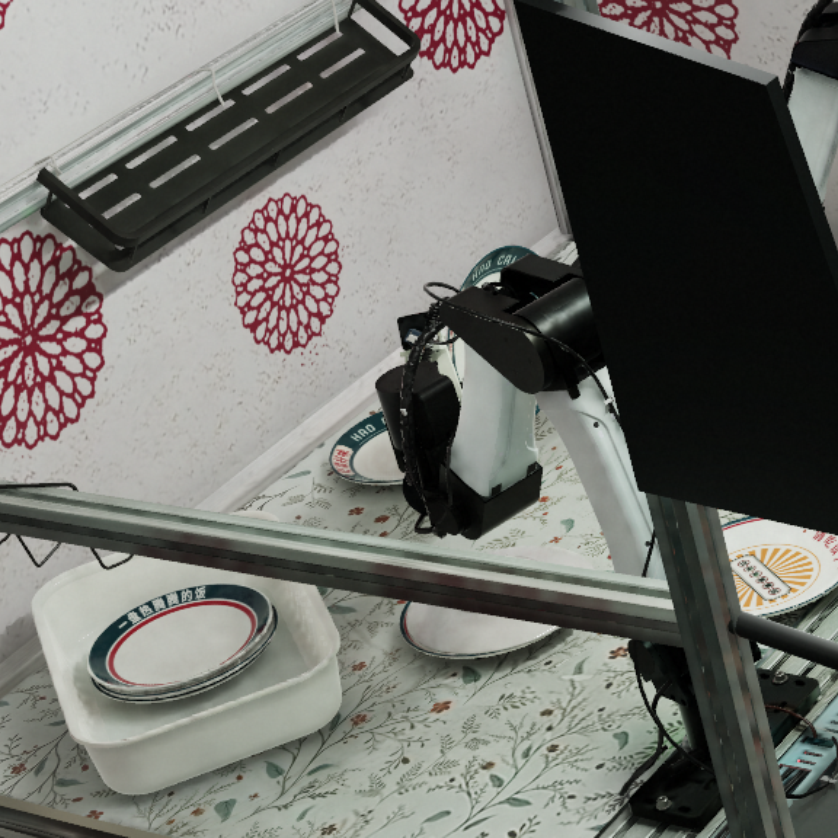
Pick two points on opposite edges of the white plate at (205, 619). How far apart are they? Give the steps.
Actual size ≈ 17.9 cm
Edge pixels: (87, 668), (272, 606)
Apparent size = sqrt((272 - 87)^2 + (668 - 606)^2) = 195 px
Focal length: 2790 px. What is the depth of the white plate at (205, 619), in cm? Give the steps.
Distance = focal length * actual size / apparent size = 2790 * 17.9 / 195 = 256.1 cm
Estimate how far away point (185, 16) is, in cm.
283.0
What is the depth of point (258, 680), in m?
2.56
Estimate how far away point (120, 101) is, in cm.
277.0
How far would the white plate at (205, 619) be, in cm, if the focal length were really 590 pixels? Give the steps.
Distance = focal length * actual size / apparent size = 590 * 17.9 / 195 = 54.2 cm
